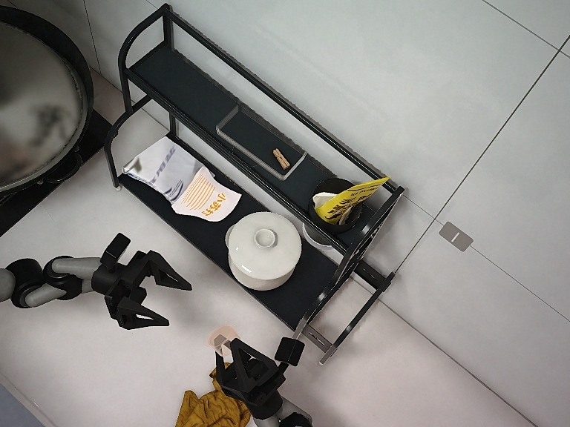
[request] From this vantage point, how far off is the white lidded pot at column 272, row 240 (inches)?
[reply] 49.0
[request] How far off is the small translucent plastic cup at column 218, row 341 from whoever took this picture (inches)?
[reply] 40.7
[request] Tell which is farther away: the clear shallow container at column 242, row 131 or the yellow printed chopstick sleeve at column 340, row 201.
[reply] clear shallow container
[request] Which object has the greater depth, the spot at column 528, row 359 or the black metal shelf at column 318, row 282?
[reply] black metal shelf at column 318, row 282
[request] depth from camera for the spot at column 554, row 153
[inches]
[reply] 30.1
[request] Distance of the spot at column 317, row 304 from the lens (inches)?
[reply] 44.5
[request] Camera-to-spot at column 269, row 265 range (inches)?
[reply] 48.8
